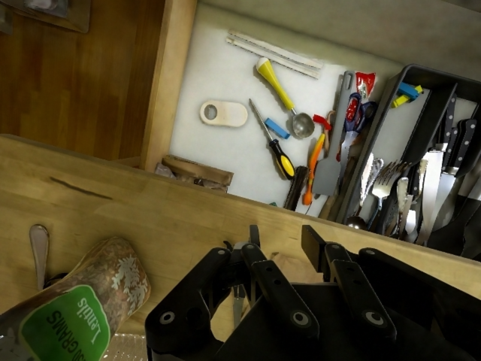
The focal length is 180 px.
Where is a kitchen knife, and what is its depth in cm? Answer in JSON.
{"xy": [463, 134], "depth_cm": 37.7}
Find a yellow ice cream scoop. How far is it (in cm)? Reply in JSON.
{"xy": [264, 67], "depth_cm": 35.5}
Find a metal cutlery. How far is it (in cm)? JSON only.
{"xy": [400, 191], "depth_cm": 39.9}
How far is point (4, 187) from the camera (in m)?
0.239
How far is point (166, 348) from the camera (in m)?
0.063
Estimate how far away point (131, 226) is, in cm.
24.7
